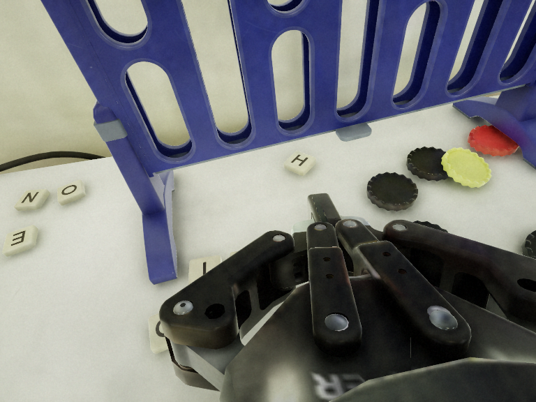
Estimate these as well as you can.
Prompt: How much should the hand move in the plane normal to the approach direction to point right at the black cable at (58, 153)?
Response: 222 millimeters left and 1 millimeter up, then it's aligned.

Prompt: Compute the distance from the fingertips to the black disc at (392, 196).
Response: 62 millimeters from the fingertips.

Prompt: How far ahead of the fingertips is the yellow disc at (463, 173), measured along the gripper's pointing direction?
Response: 33 millimeters in the pointing direction.

Prompt: Is the gripper more to the left than the yellow disc at (463, 173) is?
Response: yes

